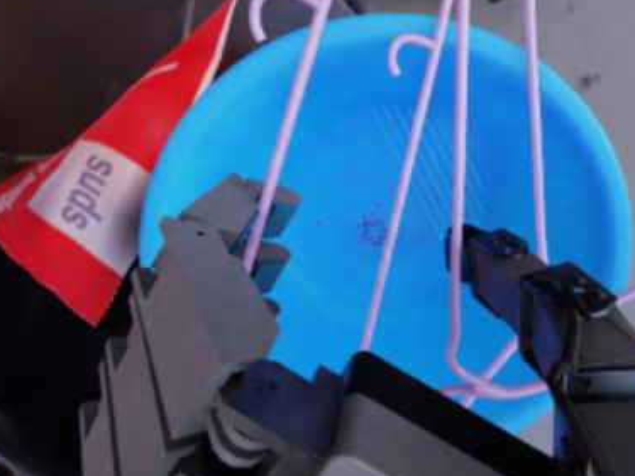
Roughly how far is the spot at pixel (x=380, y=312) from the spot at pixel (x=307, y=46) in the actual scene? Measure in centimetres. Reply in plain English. Close to 35.7 centimetres.
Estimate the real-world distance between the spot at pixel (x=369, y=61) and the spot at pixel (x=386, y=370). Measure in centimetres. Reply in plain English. The distance is about 22.1 centimetres.
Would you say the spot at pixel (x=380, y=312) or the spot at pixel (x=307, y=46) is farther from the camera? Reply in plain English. The spot at pixel (x=380, y=312) is the more distant one.
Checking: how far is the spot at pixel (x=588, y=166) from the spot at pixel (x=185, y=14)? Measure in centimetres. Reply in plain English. 37.2 centimetres or so.
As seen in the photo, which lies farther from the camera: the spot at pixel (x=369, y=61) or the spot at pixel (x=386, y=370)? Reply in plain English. It's the spot at pixel (x=369, y=61).
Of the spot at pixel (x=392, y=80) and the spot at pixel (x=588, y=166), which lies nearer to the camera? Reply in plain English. Going with the spot at pixel (x=588, y=166).
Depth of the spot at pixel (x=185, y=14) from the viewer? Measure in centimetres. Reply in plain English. About 36.7 centimetres.
